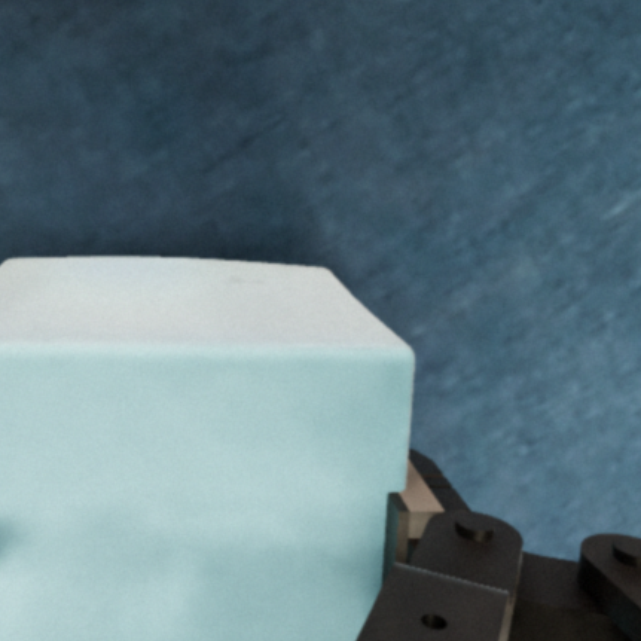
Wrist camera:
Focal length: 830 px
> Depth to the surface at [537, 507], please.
22.0 cm
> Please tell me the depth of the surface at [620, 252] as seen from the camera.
20.7 cm
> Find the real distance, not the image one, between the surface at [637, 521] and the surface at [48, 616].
15.7 cm
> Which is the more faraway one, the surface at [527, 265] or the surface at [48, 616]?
the surface at [527, 265]
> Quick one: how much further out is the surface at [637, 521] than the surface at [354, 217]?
3.3 cm
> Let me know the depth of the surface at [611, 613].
10.7 cm
